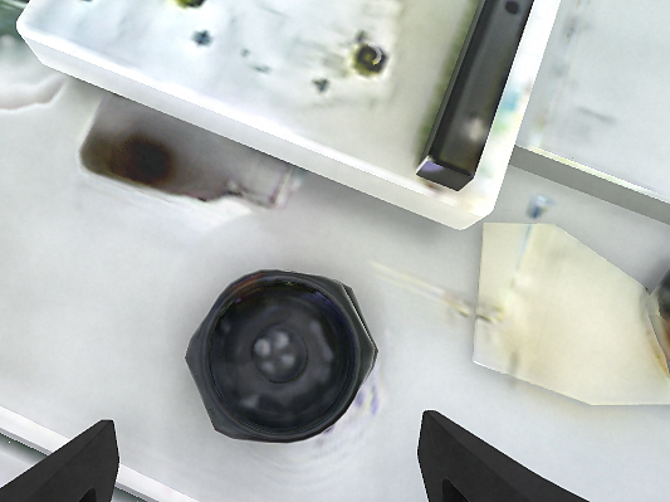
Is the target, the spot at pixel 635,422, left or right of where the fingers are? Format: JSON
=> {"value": "right"}
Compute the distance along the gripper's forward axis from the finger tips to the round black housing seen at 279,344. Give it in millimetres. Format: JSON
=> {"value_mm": 34}
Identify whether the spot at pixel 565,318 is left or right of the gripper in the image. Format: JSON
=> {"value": "right"}
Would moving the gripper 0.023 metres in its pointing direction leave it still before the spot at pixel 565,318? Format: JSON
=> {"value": true}
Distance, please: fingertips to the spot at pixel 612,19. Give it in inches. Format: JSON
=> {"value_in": 7.3}
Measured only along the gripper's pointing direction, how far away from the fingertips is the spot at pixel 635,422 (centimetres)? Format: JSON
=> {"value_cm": 3.3}
